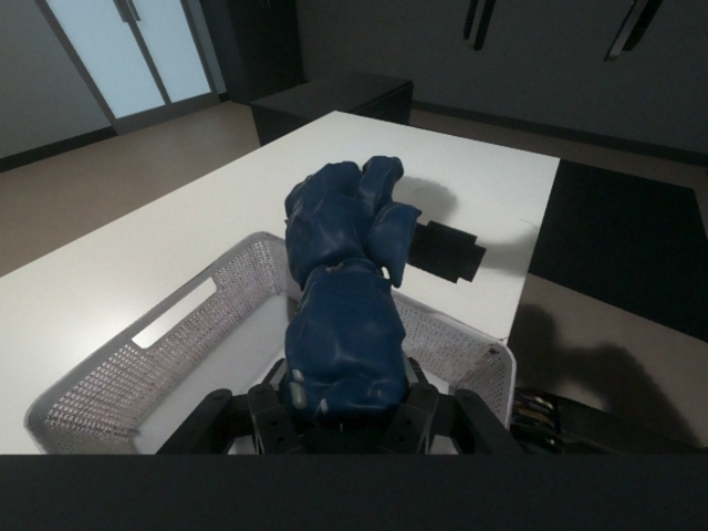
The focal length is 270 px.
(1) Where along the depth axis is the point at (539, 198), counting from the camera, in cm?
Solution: 65.3 centimetres
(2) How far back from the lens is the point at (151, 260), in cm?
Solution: 52.5 centimetres
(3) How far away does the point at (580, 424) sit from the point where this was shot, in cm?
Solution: 50.6 centimetres
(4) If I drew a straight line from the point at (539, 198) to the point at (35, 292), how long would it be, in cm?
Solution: 103.1 centimetres
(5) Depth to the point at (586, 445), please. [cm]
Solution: 48.9 centimetres
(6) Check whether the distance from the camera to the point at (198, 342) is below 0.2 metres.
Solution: no
